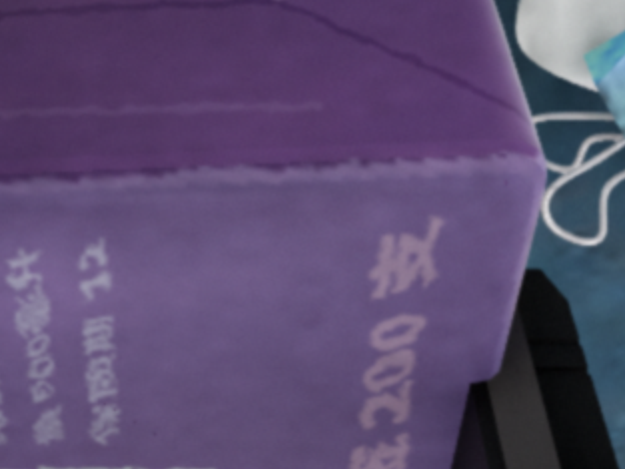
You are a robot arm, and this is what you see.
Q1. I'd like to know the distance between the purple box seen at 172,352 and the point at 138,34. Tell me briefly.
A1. I'd say 3.1 centimeters.

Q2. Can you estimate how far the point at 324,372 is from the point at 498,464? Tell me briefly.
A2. It's about 1.8 centimeters.

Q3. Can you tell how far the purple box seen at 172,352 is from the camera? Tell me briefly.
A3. The camera is 12.5 centimeters from the purple box seen at 172,352.

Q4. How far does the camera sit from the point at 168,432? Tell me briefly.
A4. It's 13.4 centimeters away.

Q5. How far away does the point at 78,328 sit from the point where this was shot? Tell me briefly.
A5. 12.2 centimeters.

